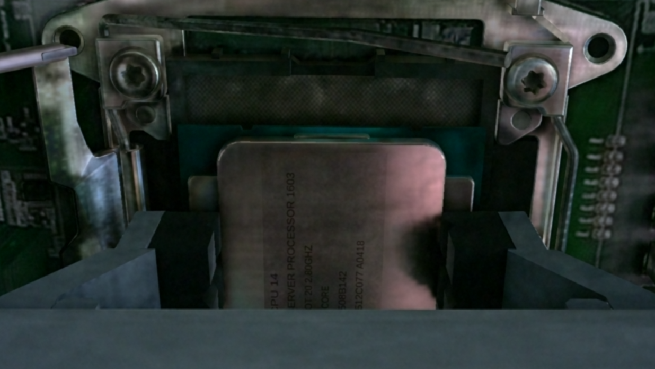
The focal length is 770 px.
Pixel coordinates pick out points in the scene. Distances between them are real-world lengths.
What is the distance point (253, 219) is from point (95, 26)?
0.044 m

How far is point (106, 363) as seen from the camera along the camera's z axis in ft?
0.247

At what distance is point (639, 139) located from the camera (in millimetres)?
145

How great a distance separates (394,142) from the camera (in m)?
0.128

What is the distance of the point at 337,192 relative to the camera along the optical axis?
0.428 ft

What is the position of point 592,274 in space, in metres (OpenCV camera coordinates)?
(0.038, 0.013, 0.109)

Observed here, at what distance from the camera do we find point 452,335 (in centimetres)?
7.9

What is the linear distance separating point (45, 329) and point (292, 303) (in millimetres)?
63

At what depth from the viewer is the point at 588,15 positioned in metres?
0.134

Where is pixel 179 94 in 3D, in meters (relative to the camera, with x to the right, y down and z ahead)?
(-0.026, -0.016, 0.137)

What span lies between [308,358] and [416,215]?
60mm

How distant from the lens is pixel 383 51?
0.137 metres

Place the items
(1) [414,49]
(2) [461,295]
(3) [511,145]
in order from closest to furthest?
(1) [414,49], (2) [461,295], (3) [511,145]

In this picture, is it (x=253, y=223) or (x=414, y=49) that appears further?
(x=253, y=223)

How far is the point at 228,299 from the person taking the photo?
0.452 feet

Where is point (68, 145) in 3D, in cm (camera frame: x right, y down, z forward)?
(-4.5, -0.7, 13.3)

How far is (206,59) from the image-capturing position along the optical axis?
0.443 feet

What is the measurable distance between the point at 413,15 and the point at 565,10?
2.6cm

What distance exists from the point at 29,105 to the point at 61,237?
0.091ft

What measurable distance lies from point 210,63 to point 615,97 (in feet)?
0.243

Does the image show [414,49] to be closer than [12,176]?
Yes

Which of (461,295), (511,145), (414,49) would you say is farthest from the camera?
(511,145)
